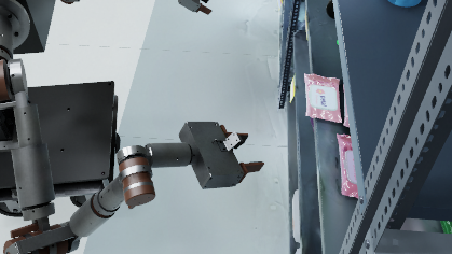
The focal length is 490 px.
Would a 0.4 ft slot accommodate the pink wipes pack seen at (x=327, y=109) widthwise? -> Yes.
